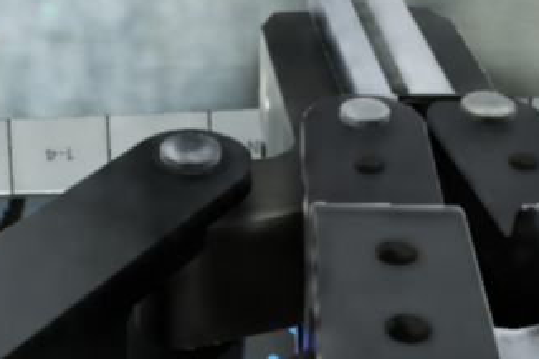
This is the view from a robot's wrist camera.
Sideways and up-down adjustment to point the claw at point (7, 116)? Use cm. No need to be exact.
5 to the left, 3 down
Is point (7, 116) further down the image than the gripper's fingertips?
yes
